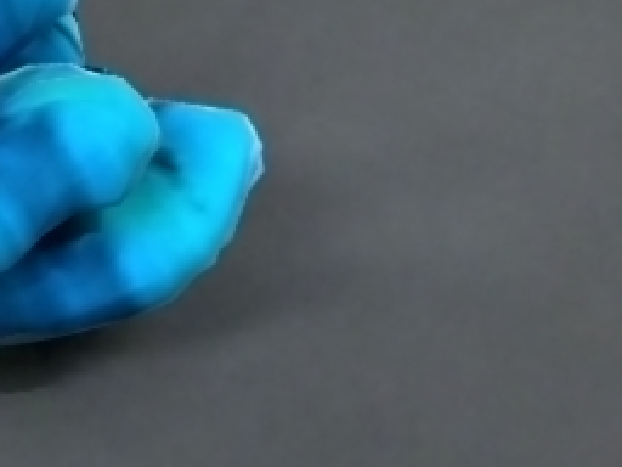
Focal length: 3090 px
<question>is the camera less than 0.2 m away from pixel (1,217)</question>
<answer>No.</answer>
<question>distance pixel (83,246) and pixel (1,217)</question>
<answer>Roughly 0.021 m.</answer>
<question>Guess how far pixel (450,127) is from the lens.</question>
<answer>Roughly 0.554 m.</answer>
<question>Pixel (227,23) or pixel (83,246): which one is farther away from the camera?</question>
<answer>Pixel (227,23).</answer>
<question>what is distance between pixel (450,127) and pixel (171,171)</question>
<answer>Roughly 0.093 m.</answer>
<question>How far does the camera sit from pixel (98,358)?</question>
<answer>Roughly 0.496 m.</answer>
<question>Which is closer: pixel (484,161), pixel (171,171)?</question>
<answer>Pixel (171,171).</answer>
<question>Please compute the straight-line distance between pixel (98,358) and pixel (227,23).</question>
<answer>Roughly 0.101 m.</answer>
